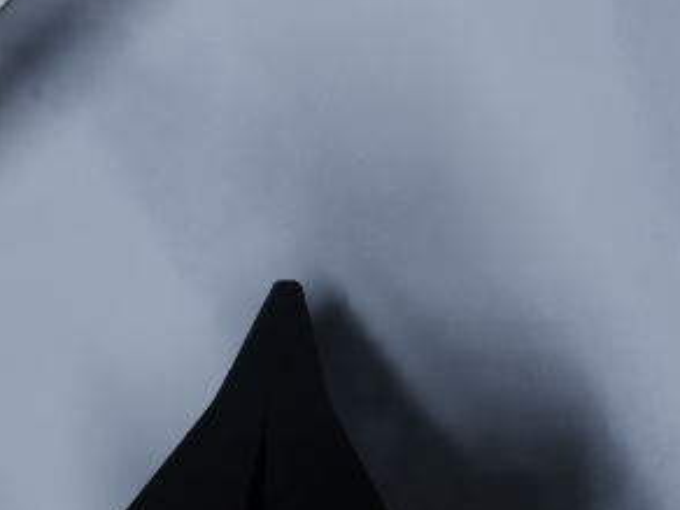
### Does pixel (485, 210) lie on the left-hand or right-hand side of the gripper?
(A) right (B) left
(A) right

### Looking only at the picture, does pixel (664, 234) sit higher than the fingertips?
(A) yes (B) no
(A) yes

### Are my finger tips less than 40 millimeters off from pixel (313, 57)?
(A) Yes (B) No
(B) No

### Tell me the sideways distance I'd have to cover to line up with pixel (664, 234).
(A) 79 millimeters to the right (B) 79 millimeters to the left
(A) 79 millimeters to the right

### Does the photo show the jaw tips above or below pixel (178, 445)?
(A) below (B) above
(B) above

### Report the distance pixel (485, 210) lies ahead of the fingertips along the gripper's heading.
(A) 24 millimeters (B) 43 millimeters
(A) 24 millimeters

